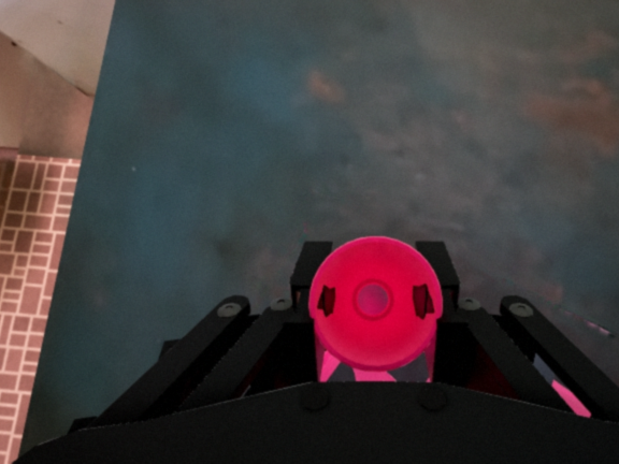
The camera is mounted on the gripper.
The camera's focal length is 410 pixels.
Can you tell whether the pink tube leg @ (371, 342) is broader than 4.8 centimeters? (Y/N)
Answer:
N
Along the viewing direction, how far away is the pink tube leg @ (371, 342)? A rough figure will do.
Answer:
roughly 11 centimeters
